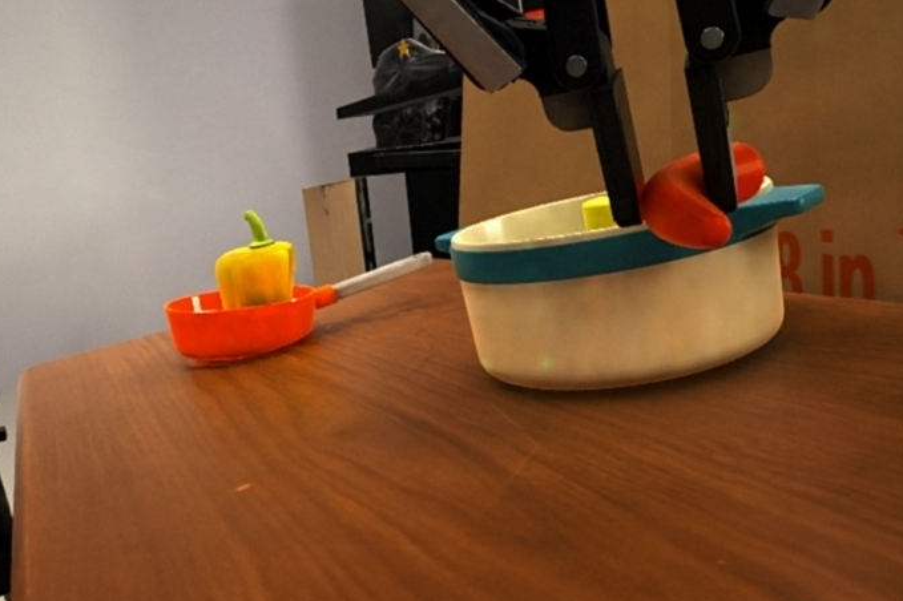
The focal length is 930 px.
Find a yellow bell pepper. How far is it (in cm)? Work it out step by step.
Pixel: (241, 281)
Edges: (218, 259), (294, 259)
Size in the image = 294 − 218 = 76 px
True size ≈ 4.3 cm
Distance = focal length × true size / size in the image = 930 × 4.3 / 76 = 52.6 cm
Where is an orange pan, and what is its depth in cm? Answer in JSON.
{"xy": [216, 326], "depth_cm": 50.0}
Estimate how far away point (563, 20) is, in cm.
21.6
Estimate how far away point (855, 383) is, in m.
0.279
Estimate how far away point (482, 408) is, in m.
0.333
